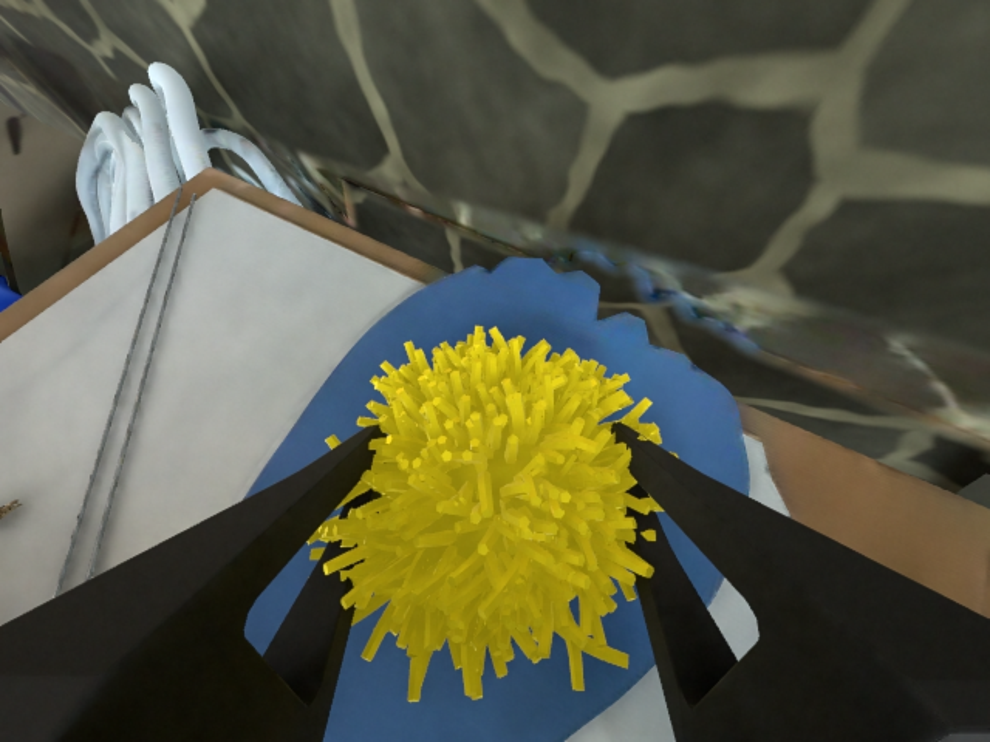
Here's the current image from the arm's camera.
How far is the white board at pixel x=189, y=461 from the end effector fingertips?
Around 15.7 cm, I'd say.
